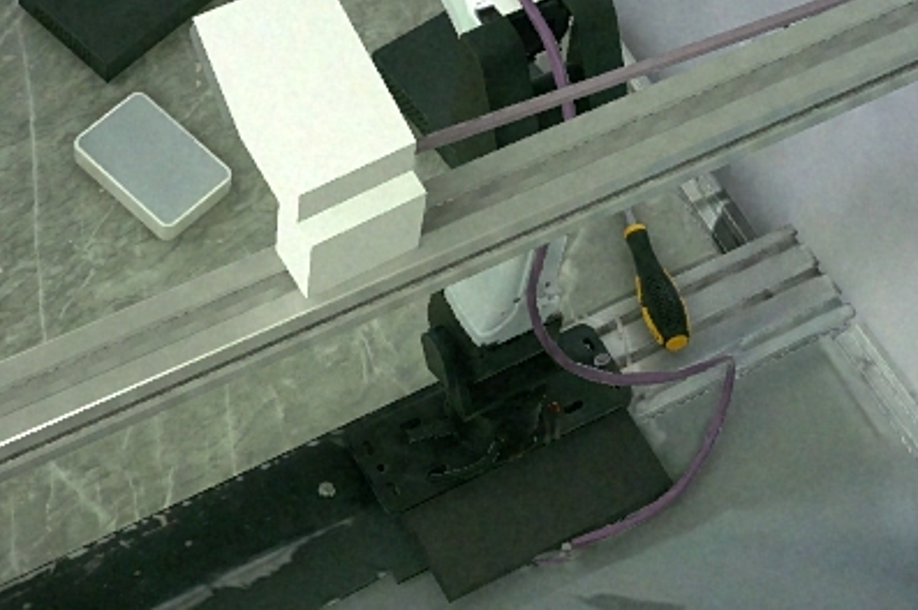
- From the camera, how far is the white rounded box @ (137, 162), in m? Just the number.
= 2.01
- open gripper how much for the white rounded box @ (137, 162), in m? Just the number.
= 0.07
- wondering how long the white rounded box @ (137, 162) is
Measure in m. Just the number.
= 0.11
